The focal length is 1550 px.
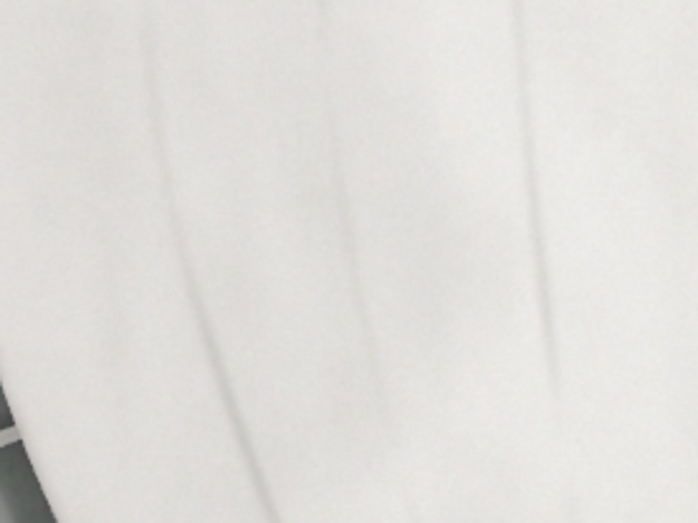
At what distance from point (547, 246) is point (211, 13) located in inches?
3.05

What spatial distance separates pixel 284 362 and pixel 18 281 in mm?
51

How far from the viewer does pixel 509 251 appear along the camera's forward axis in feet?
0.97

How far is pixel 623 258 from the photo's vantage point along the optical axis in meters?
0.30

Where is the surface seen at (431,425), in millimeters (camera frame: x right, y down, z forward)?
(15, 31, 290)

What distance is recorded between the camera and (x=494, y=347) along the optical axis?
0.964ft

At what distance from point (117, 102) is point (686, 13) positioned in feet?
0.37

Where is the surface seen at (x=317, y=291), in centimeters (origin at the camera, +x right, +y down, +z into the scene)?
(-0.6, 0.6, 29.1)

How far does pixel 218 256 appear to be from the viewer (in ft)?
0.95

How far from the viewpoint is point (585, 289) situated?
29.8 centimetres

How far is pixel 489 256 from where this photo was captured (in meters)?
0.30

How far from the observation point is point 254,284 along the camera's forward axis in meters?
0.29

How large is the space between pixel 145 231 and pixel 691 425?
10.9 cm

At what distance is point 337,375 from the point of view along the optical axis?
289 millimetres

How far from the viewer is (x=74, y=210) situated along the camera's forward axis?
0.941 feet

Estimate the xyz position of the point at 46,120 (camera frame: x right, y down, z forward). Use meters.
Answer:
(-0.056, -0.026, 0.289)

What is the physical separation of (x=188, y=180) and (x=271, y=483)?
5.9cm

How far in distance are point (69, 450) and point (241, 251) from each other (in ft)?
0.16
